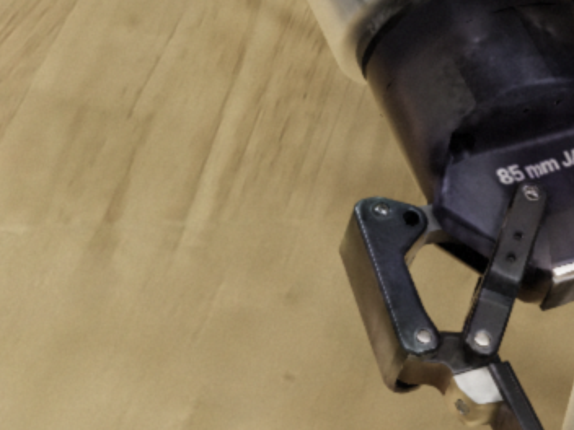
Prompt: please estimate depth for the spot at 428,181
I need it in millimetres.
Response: 1130 mm

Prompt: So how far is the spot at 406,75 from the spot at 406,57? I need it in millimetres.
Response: 6 mm

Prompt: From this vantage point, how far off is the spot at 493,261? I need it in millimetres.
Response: 1099 mm

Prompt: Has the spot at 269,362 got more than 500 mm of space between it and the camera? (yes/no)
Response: yes

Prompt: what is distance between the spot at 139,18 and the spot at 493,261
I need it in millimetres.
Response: 316 mm

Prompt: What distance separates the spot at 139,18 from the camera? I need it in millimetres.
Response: 1375 mm

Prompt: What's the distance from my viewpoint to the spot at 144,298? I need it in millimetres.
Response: 1257 mm

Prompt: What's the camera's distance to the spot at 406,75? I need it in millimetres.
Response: 1133 mm

